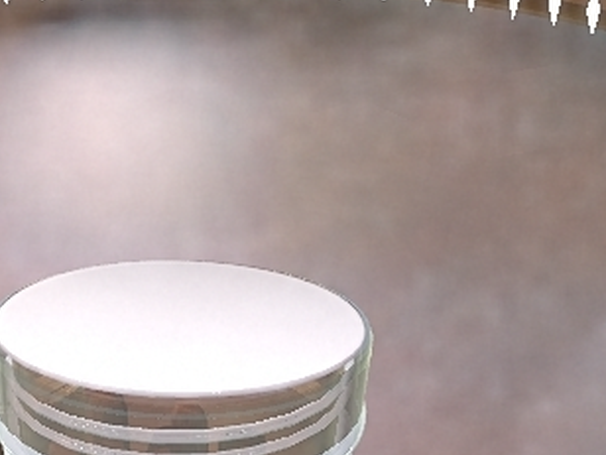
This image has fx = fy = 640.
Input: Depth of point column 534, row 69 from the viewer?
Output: 31.1 cm
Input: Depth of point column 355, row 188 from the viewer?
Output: 32.7 cm
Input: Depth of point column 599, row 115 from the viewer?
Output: 31.4 cm
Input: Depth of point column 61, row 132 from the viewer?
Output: 32.6 cm
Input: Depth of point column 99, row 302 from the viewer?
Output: 9.0 cm
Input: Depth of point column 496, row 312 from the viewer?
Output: 33.7 cm
